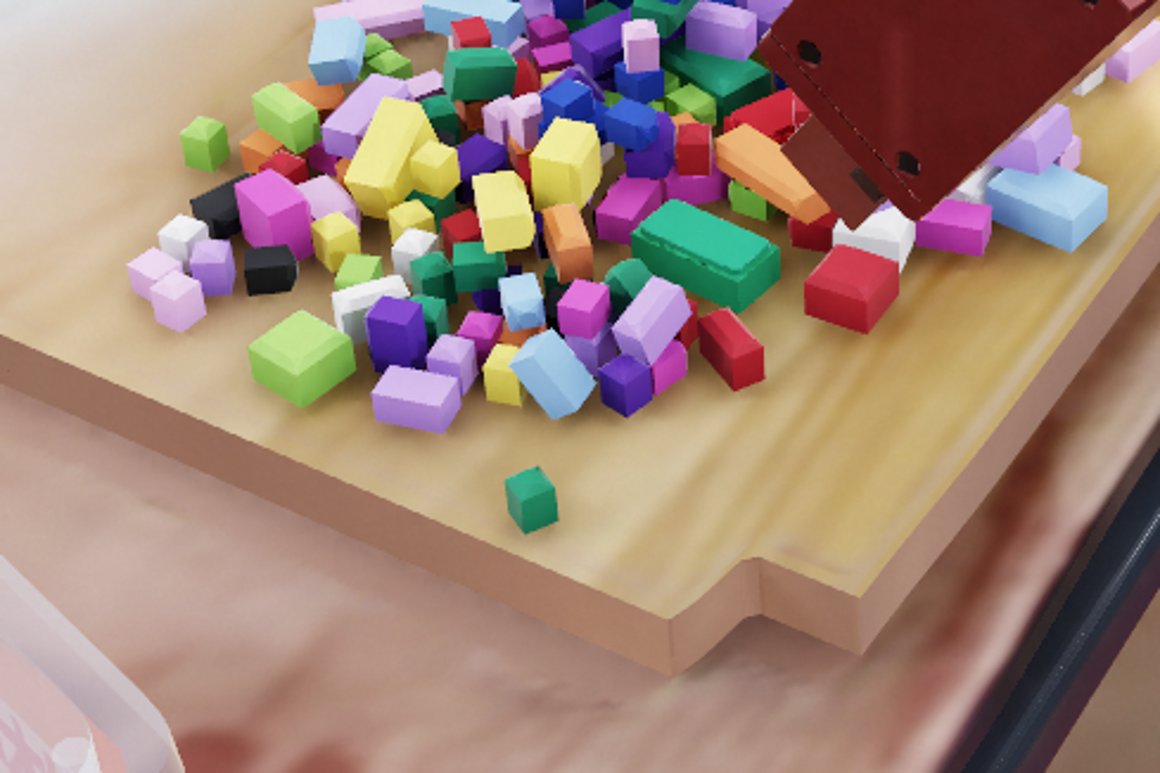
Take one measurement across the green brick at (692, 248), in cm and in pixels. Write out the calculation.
Physical size ≈ 3.4 cm
Endpoints: (640, 225), (773, 285)
Size in pixels = √((773 - 640)² + (285 - 225)²) = 146 px
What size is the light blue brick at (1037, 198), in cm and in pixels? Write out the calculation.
Physical size ≈ 2.8 cm
Endpoints: (992, 180), (1100, 223)
Size in pixels = √((1100 - 992)² + (223 - 180)²) = 116 px
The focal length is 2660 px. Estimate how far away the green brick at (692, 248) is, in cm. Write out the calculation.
Distance = focal length · physical size / size in pixels = 2660 · 3.4 / 146 = 61.9 cm
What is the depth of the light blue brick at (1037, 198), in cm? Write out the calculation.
Distance = focal length · physical size / size in pixels = 2660 · 2.8 / 116 = 64.2 cm
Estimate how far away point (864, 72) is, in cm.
45.5
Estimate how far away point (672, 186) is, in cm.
64.0
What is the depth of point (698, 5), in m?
0.676
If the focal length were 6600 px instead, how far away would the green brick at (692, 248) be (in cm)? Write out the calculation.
Distance = focal length · physical size / size in pixels = 6600 · 3.4 / 146 = 153.7 cm
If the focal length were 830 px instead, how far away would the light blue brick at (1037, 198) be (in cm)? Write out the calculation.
Distance = focal length · physical size / size in pixels = 830 · 2.8 / 116 = 20.0 cm
